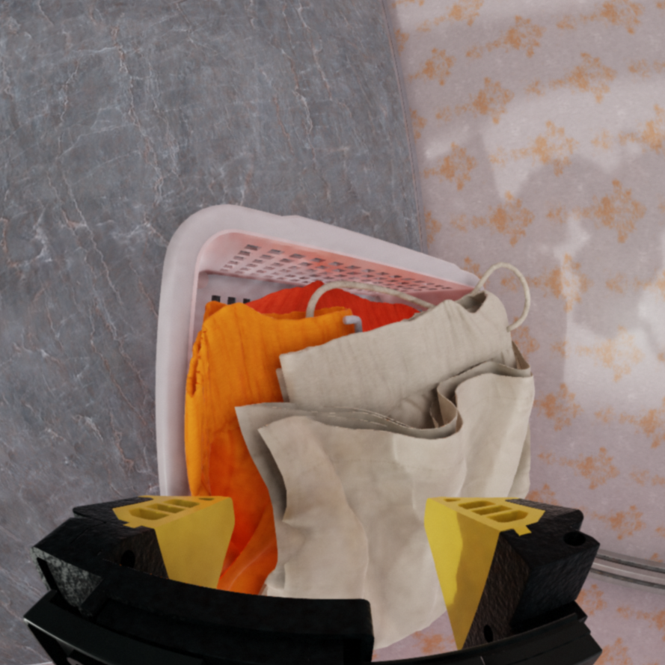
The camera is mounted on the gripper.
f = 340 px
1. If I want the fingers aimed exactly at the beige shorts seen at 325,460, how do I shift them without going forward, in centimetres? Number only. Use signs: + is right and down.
-0.1, -2.1
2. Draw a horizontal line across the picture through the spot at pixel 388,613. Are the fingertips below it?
no
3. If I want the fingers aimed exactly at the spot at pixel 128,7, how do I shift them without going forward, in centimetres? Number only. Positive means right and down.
-16.2, -32.1
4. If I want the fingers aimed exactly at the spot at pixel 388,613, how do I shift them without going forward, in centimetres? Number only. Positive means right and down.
4.2, 13.9
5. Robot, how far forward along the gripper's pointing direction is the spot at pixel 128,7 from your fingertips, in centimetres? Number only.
3.9
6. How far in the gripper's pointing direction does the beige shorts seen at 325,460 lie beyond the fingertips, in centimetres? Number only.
1.1
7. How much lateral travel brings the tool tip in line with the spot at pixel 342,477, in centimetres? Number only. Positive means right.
0.7
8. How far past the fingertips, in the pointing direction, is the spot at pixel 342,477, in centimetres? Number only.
3.8
